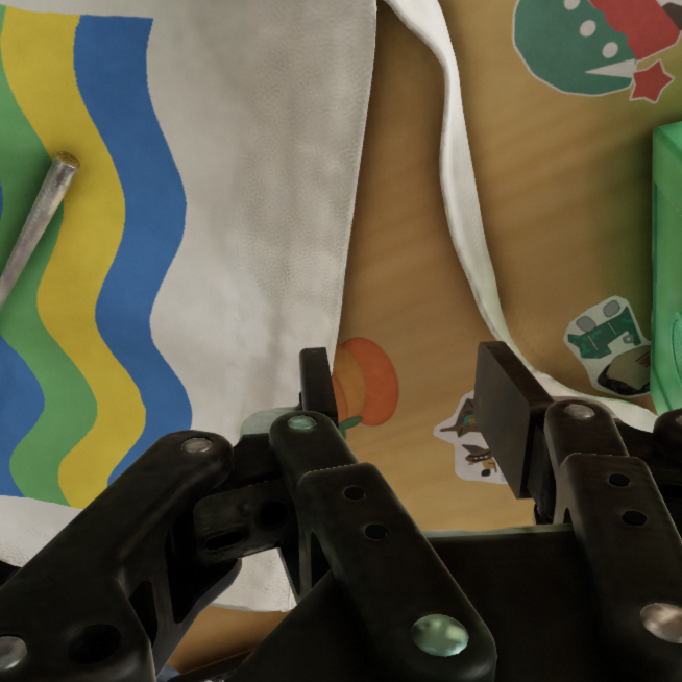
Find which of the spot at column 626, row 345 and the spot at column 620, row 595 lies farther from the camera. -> the spot at column 626, row 345
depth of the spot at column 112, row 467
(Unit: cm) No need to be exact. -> ~35 cm
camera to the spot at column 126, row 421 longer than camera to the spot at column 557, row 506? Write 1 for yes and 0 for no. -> 1
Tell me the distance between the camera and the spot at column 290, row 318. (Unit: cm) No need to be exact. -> ~29 cm
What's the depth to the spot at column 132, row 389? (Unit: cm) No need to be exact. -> ~32 cm
